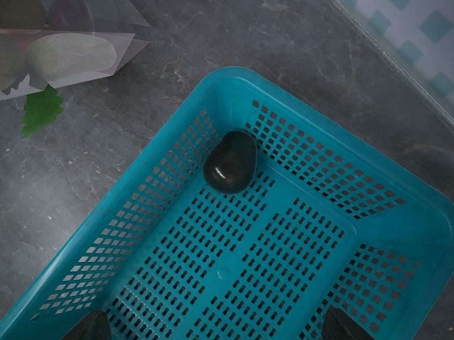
Along the gripper's own axes, the leafy vegetable is offset from the fingertips by 16.6cm left, 4.0cm up and 20.5cm forward.
Right now, the dark avocado is 19.4cm from the gripper tips.
Along the gripper's pointing direction, the teal plastic basket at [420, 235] lies ahead of the fingertips by 12.7cm.
The forward offset of pixel [205, 193] from the gripper's fingertips along the gripper's axis is 23.0cm.
Pixel [198, 275] lies roughly 23.3cm from the fingertips.
